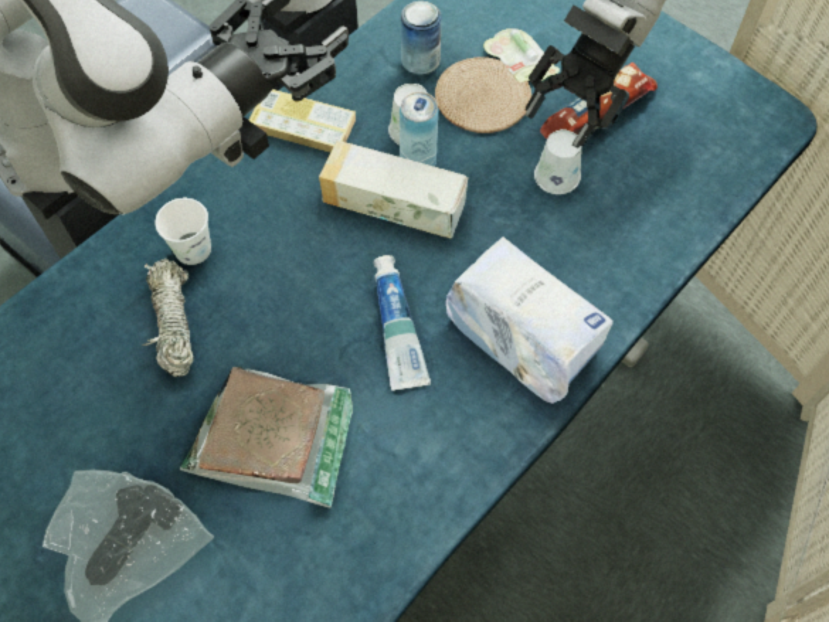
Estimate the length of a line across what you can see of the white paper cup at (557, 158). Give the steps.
True size ≈ 9.9 cm
Edge pixels: (557, 130), (557, 193)
Size in pixels = 193 - 130 = 63 px
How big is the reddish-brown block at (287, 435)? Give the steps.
True size ≈ 18.7 cm
Edge pixels: (205, 415), (342, 449)
Size in pixels = √((342 - 205)² + (449 - 415)²) = 141 px
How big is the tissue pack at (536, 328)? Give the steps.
True size ≈ 20.7 cm
Edge pixels: (463, 272), (585, 365)
Size in pixels = √((585 - 463)² + (365 - 272)²) = 153 px
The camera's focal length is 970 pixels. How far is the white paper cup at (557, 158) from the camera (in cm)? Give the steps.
Distance from the camera = focal length × true size / size in pixels = 970 × 9.9 / 63 = 152.4 cm
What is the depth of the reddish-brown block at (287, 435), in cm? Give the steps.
Distance from the camera = focal length × true size / size in pixels = 970 × 18.7 / 141 = 128.6 cm
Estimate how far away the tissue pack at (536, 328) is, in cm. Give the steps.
Distance from the camera = focal length × true size / size in pixels = 970 × 20.7 / 153 = 131.2 cm
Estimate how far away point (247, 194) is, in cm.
149.5
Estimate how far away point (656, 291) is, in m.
1.440
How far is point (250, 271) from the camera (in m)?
1.430
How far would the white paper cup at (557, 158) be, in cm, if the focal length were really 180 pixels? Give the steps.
Distance from the camera = focal length × true size / size in pixels = 180 × 9.9 / 63 = 28.3 cm
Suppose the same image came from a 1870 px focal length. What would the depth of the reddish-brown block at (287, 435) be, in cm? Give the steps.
Distance from the camera = focal length × true size / size in pixels = 1870 × 18.7 / 141 = 248.0 cm
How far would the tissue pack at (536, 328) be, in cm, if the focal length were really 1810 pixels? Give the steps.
Distance from the camera = focal length × true size / size in pixels = 1810 × 20.7 / 153 = 244.9 cm
